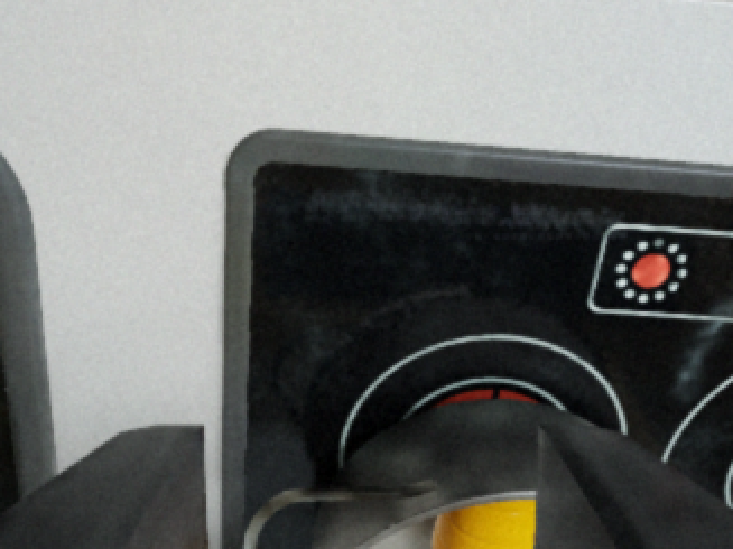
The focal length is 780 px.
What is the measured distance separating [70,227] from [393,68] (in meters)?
0.099

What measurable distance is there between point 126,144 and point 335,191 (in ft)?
0.184

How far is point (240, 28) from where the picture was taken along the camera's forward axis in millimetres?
192

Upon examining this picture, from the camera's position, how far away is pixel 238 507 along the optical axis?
0.257 metres

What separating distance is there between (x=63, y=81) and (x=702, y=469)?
22.6 cm

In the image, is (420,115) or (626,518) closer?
(626,518)

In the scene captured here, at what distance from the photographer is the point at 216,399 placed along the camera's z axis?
0.243 meters

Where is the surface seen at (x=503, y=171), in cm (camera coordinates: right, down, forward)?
(3.6, -2.8, 20.7)

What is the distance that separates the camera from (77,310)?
8.94 inches

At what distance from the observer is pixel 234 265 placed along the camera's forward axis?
217mm

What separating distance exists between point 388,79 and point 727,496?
180 mm

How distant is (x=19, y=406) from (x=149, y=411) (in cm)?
3.8

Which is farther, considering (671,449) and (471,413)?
(671,449)

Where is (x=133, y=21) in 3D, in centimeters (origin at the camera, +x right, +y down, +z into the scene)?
(-5.7, -6.2, 19.1)

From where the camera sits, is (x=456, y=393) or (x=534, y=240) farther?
(x=456, y=393)

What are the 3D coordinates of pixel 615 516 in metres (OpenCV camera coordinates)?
(0.027, 0.027, 0.086)

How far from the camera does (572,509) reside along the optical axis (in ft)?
0.320

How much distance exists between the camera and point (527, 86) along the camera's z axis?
201mm

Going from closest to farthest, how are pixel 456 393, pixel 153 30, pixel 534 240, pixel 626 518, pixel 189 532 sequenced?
1. pixel 626 518
2. pixel 189 532
3. pixel 153 30
4. pixel 534 240
5. pixel 456 393

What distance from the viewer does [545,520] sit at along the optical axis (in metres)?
0.113

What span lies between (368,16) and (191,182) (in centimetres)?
6.4

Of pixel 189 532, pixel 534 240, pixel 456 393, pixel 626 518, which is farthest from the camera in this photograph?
pixel 456 393

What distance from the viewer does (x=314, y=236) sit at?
0.701ft
